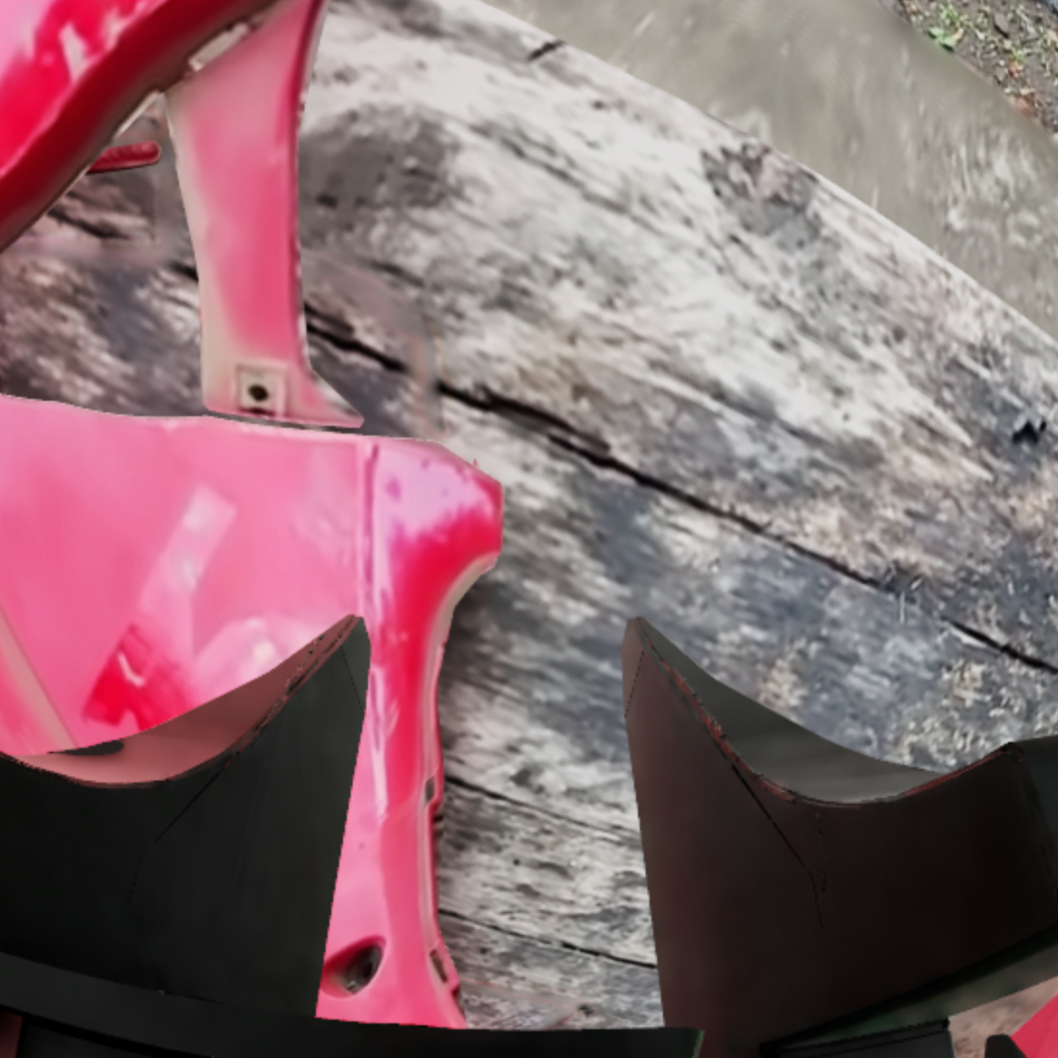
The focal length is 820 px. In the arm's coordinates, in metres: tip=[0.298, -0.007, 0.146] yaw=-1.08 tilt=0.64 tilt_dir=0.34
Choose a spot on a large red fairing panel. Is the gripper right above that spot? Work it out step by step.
Large red fairing panel: pixel (20, 621)
Where the gripper would land: (467, 500)
Offset right in the image ≈ -0.149 m
Offset up in the image ≈ -0.041 m
Image right, in the arm's axes = (cos(yaw), sin(yaw)) = (cos(-1.08), sin(-1.08)) = (0.471, -0.882)
Image up, in the arm's axes = (-sin(yaw), cos(yaw)) = (0.882, 0.471)
Move = offset right × image right + offset up × image up = -0.149 × (0.471, -0.882) + (-0.041) × (0.882, 0.471) = (-0.106, 0.112) m
Goal = tip + move = (0.298, -0.007) + (-0.106, 0.112) = (0.192, 0.105) m
Distance to move = √((-0.106)² + 0.112²) = 0.154 m
Lined up (within 0.02 m)? 0.154 ≥ 0.02, so no
